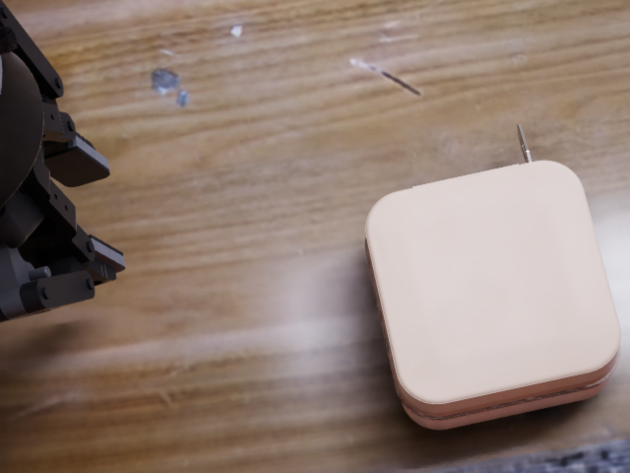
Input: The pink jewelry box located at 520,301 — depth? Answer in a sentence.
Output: The distance from the camera to the pink jewelry box located at 520,301 is 77.2cm.
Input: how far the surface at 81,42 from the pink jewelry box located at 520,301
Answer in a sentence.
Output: The segment joining the surface at 81,42 and the pink jewelry box located at 520,301 has a length of 26.2cm.
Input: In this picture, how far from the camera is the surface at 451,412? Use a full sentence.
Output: The distance between the camera and the surface at 451,412 comes out to 78.0cm.
